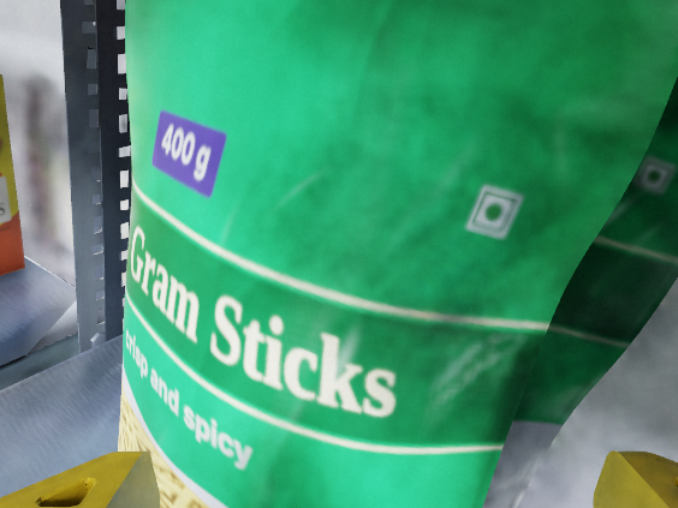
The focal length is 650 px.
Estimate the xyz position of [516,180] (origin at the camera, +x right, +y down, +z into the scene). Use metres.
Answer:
(0.038, -0.016, 0.139)

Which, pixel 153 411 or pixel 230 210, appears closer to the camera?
pixel 230 210

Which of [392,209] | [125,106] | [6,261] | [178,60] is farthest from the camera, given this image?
[6,261]

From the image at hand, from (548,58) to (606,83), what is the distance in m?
0.012

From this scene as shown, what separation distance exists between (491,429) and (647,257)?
0.315 feet

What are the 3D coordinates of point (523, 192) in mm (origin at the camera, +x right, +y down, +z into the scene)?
(40, -13, 139)

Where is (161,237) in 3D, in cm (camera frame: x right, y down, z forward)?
(-5.8, -0.6, 21.2)

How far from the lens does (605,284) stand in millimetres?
230

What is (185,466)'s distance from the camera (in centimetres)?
21.0

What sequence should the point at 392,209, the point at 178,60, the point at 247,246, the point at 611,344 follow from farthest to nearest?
the point at 611,344
the point at 178,60
the point at 247,246
the point at 392,209

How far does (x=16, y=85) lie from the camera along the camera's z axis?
1.909 feet

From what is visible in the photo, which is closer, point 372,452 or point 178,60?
point 372,452

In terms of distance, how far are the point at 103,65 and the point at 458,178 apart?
1.051ft

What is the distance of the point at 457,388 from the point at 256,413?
5.7 cm

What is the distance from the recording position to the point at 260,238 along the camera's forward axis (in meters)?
0.173

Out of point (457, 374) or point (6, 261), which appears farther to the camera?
point (6, 261)

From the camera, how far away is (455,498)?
17.9cm

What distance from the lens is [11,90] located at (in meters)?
0.589

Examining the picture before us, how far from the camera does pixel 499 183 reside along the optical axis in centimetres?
14.1

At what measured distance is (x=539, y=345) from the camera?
0.494ft

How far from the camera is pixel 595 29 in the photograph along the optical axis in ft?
0.403

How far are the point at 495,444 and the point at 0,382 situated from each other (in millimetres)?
389

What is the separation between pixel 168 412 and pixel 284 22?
12.7 centimetres
